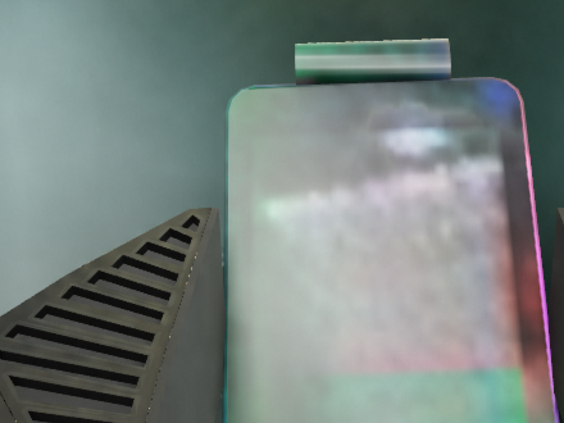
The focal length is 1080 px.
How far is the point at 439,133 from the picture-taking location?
0.176 m

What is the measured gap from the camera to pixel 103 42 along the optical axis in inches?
9.52

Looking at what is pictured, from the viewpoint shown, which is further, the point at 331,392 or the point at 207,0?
the point at 207,0

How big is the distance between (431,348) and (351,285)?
0.016 metres

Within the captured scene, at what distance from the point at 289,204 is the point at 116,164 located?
2.68 inches

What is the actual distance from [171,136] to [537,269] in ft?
0.314

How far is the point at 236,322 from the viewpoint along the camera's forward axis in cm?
16.6

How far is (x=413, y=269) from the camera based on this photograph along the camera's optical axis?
0.167 meters

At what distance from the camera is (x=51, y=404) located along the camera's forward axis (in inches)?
4.61

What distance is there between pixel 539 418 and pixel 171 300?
0.060m

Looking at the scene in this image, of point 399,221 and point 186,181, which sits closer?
point 399,221

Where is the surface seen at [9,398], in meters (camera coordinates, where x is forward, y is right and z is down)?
(0.119, -0.029, 0.020)

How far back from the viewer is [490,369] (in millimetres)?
161

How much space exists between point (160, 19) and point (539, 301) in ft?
0.391

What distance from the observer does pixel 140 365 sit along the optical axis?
0.410 feet

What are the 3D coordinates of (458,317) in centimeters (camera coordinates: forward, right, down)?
(16.4, 2.7, 1.6)

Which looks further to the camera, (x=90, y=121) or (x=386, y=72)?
(x=90, y=121)

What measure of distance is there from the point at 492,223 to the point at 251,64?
89 millimetres

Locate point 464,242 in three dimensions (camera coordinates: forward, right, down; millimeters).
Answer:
(169, 29, 5)

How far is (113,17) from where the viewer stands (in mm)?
245

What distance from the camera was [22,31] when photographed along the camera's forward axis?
0.243m
